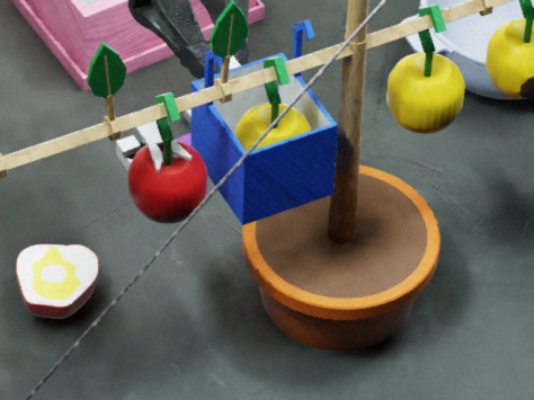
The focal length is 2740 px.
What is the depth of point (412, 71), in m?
1.642
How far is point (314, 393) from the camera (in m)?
1.704
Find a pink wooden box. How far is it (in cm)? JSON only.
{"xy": [63, 58], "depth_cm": 189.3}
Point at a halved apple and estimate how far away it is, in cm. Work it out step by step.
Position in the image: (70, 272)
Edge pixels: (18, 281), (96, 281)
Apparent span = 96 - 18 = 78 px
Real span: about 5.0 cm
Depth = focal length * real span / apparent span = 2740 * 5.0 / 78 = 175.6 cm
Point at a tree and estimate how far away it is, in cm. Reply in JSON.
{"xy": [361, 240], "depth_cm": 171.2}
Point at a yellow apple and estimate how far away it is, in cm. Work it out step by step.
Position in the image: (430, 108)
Edge pixels: (401, 60), (450, 123)
Apparent span = sqrt((450 - 401)^2 + (123 - 60)^2) = 80 px
Real span: about 4.8 cm
Depth = focal length * real span / apparent span = 2740 * 4.8 / 80 = 164.4 cm
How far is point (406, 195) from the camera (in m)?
1.738
